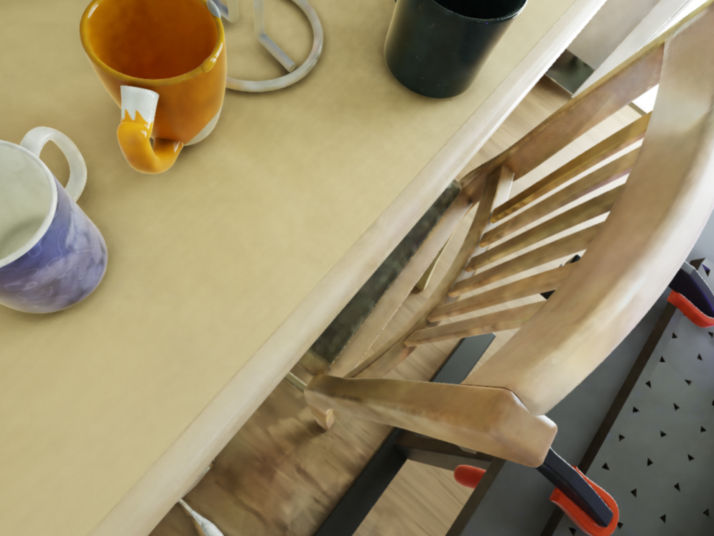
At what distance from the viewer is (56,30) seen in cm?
37.1

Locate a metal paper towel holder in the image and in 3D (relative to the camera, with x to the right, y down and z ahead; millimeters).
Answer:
[308, 62], at (-43, -184, 396)

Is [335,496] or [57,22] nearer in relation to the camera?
[57,22]

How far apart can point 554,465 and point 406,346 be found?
0.28 metres

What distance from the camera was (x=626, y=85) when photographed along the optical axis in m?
0.49

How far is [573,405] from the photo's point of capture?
339 millimetres

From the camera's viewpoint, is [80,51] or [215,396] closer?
[215,396]

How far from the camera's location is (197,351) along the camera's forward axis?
30.8 centimetres

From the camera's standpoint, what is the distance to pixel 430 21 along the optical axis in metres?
0.35

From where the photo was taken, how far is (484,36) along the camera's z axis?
35.2cm

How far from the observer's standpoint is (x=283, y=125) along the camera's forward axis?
38.1cm

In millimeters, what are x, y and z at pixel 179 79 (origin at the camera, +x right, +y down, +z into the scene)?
(-109, -116, 271)

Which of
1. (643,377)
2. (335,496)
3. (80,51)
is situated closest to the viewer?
(643,377)

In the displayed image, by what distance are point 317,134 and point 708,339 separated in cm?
36.8

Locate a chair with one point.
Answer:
(540, 377)

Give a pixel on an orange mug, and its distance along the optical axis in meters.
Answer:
[146, 77], 0.344 meters

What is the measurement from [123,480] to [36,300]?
0.12 meters

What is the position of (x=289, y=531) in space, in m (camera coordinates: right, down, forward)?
(-0.145, 0.567, 0.958)

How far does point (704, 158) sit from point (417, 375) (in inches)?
34.86

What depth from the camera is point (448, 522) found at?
102.1 centimetres
